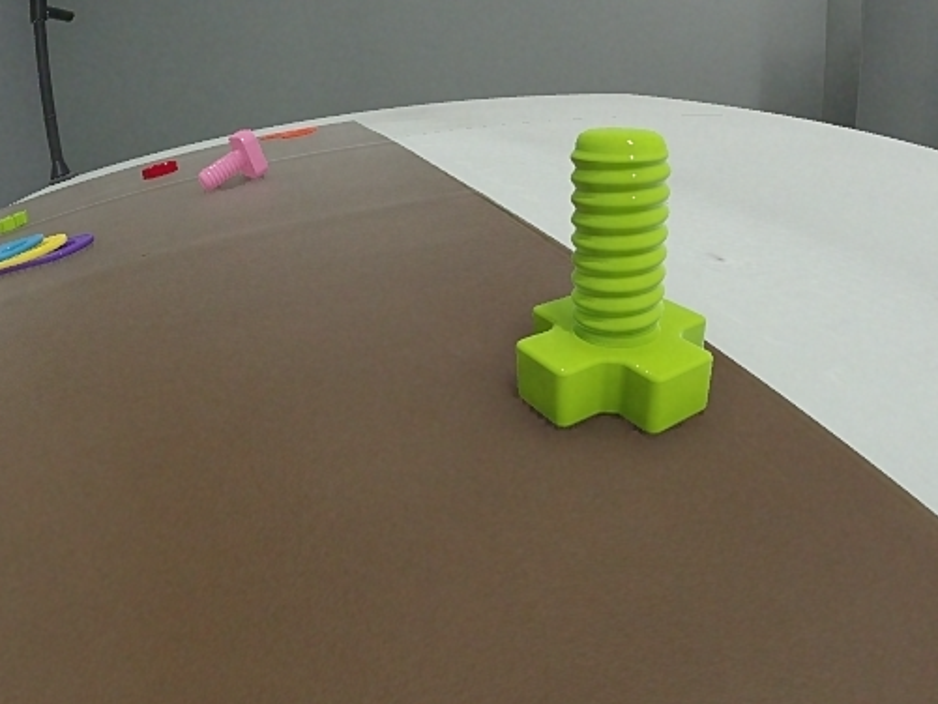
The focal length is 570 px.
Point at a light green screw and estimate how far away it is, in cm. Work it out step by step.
Position in the image: (643, 337)
Edge pixels: (609, 413), (633, 127)
Apparent span = √((633 − 609)² + (413 − 127)²) = 287 px
Actual span ≈ 5.8 cm
Depth = focal length × actual span / apparent span = 570 × 5.8 / 287 = 11.5 cm
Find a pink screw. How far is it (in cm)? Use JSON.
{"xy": [251, 161], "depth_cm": 43.1}
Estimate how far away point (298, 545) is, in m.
0.089
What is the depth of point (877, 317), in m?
0.168
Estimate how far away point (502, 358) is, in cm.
14.5
